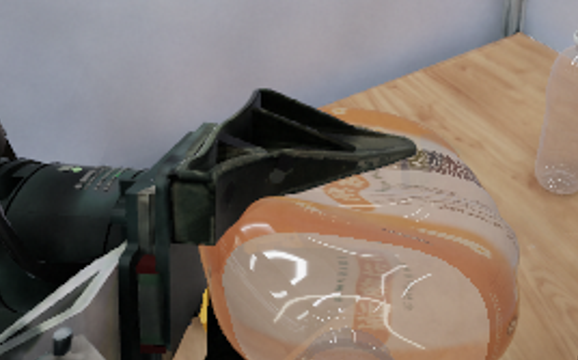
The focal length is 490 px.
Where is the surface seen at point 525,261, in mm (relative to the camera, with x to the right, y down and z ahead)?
(245, 80, 490)

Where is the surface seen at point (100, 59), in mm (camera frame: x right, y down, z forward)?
(-228, -158, 639)

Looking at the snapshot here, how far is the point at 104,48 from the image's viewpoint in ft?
2.07

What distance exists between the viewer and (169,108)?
0.71 metres

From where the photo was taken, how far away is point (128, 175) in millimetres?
203

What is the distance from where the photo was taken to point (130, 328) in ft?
0.55

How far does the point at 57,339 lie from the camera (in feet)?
0.41

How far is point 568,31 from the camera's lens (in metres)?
0.73

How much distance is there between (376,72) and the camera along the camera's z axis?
802mm

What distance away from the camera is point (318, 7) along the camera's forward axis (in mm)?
691

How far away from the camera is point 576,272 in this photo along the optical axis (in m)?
0.47
